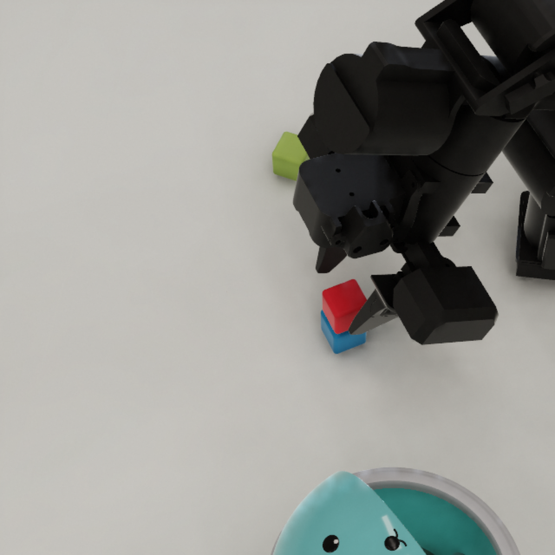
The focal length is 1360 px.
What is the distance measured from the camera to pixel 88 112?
1.114m

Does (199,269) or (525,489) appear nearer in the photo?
(525,489)

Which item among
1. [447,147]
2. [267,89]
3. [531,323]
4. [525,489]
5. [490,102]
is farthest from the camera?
[267,89]

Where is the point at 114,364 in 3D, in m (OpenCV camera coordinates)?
(-0.119, 0.063, 0.984)

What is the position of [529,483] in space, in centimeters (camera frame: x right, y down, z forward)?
(17.1, 14.0, 92.0)

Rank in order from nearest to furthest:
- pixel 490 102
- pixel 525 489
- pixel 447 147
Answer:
1. pixel 490 102
2. pixel 447 147
3. pixel 525 489

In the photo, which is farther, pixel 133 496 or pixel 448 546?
pixel 133 496

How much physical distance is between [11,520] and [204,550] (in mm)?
134

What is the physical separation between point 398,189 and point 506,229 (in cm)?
22.4

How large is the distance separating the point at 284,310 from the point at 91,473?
186 mm

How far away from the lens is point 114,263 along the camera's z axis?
3.385 ft

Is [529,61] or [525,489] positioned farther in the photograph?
[525,489]

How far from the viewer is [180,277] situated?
102.2 cm

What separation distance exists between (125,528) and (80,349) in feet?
0.480

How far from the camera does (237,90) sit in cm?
112.0

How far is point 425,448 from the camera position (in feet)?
3.075

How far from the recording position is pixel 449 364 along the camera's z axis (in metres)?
0.972

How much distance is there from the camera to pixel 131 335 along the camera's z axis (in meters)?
0.996

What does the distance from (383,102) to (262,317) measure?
290 mm

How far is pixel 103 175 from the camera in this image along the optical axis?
42.43 inches

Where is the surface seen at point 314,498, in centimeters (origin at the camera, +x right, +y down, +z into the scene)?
(2.0, 12.1, 74.3)

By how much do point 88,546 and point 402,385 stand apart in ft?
0.808

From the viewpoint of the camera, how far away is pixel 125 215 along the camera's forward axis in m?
1.056
